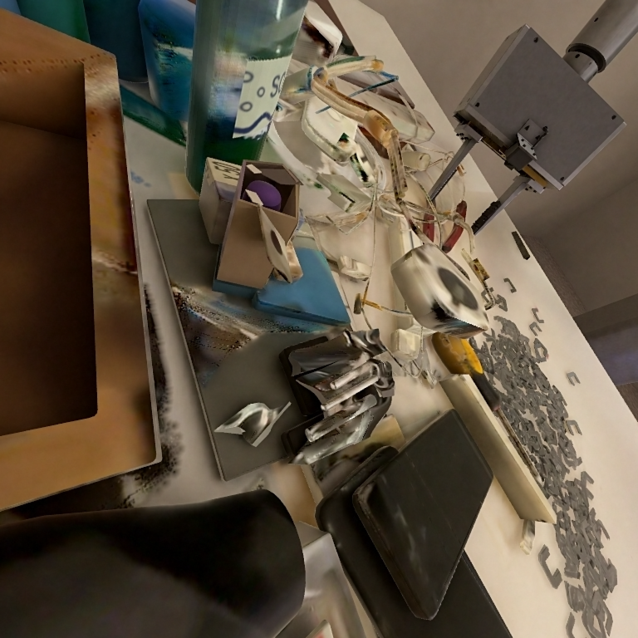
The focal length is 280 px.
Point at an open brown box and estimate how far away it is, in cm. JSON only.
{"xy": [242, 245], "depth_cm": 17.0}
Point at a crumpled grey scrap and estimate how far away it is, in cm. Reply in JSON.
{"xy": [360, 336], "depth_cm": 22.2}
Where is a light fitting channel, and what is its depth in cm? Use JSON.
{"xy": [519, 484], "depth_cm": 25.3}
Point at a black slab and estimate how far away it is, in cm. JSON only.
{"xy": [422, 552], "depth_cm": 15.7}
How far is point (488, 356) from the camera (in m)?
0.333
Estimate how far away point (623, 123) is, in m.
0.319
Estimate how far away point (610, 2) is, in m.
0.283
